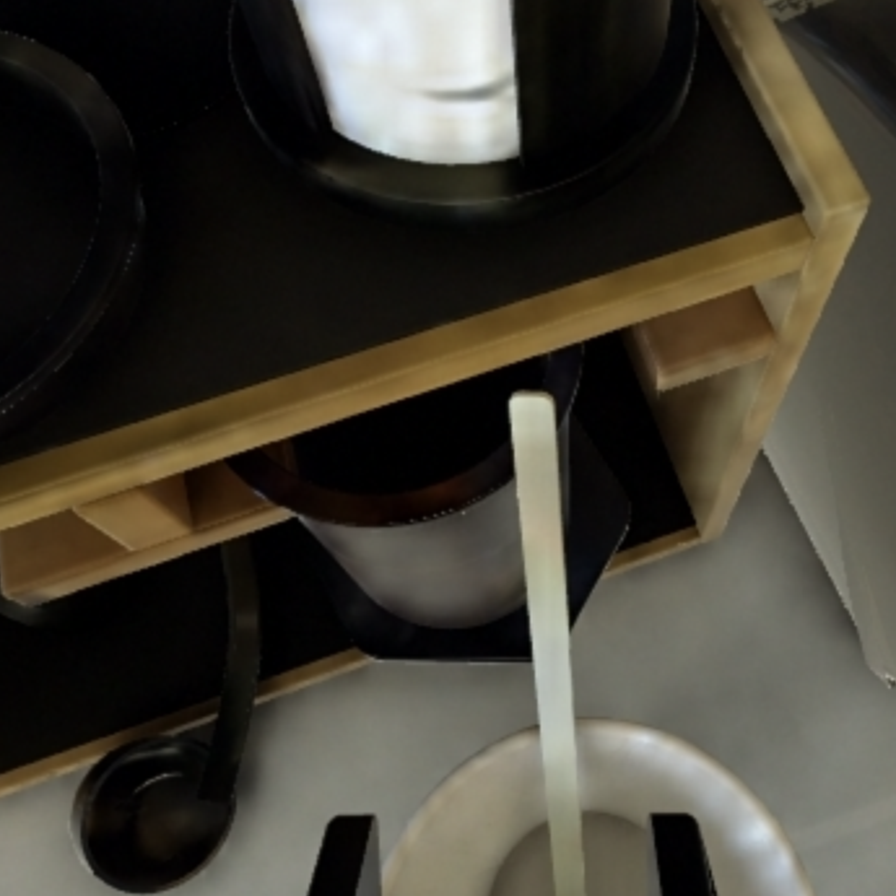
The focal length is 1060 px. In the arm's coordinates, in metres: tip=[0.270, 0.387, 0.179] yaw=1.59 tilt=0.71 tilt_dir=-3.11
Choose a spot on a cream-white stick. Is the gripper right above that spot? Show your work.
Cream-white stick: pixel (557, 699)
Where the gripper would land: (546, 845)
Error right in the image ~ 0.005 m
Error up in the image ~ 0.027 m
Image right, in the arm's axes = (cos(yaw), sin(yaw)) = (cos(1.59), sin(1.59)) = (-0.019, 1.000)
Image up, in the arm's axes = (-sin(yaw), cos(yaw)) = (-1.000, -0.019)
Move = error right * image right + error up * image up = 0.005 * (-0.019, 1.000) + 0.027 * (-1.000, -0.019) = (-0.027, 0.004) m
Target = tip + move = (0.270, 0.387) + (-0.027, 0.004) = (0.243, 0.391) m
Distance to move = sqrt((-0.027)**2 + 0.004**2) = 0.027 m
Lined up (within 0.02 m)? 0.027 >= 0.02, so no
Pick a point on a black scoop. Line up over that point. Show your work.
Black scoop: pixel (162, 827)
Where the gripper would land: (546, 845)
Error right in the image ~ -0.111 m
Error up in the image ~ 0.004 m
Image right, in the arm's axes = (cos(yaw), sin(yaw)) = (cos(1.59), sin(1.59)) = (-0.019, 1.000)
Image up, in the arm's axes = (-sin(yaw), cos(yaw)) = (-1.000, -0.019)
Move = error right * image right + error up * image up = -0.111 * (-0.019, 1.000) + 0.004 * (-1.000, -0.019) = (-0.002, -0.111) m
Target = tip + move = (0.270, 0.387) + (-0.002, -0.111) = (0.268, 0.276) m
Distance to move = sqrt((-0.002)**2 + (-0.111)**2) = 0.111 m
Already lined up (within 0.02 m)? 0.111 >= 0.02, so no
